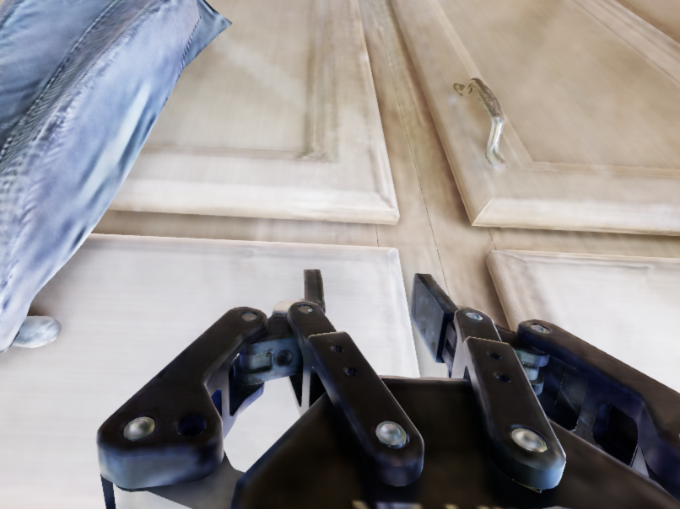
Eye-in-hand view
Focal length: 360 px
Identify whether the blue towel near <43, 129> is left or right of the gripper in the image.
left
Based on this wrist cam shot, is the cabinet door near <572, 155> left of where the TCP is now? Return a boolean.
false
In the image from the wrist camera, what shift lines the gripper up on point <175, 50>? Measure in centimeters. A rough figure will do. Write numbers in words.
left: thirteen centimetres, then up: thirteen centimetres
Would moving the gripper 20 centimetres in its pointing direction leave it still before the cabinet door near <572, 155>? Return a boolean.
false
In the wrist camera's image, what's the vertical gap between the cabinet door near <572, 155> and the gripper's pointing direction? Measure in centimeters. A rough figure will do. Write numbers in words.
up: five centimetres
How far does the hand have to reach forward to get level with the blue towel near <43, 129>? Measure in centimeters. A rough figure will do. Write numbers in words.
one centimetre
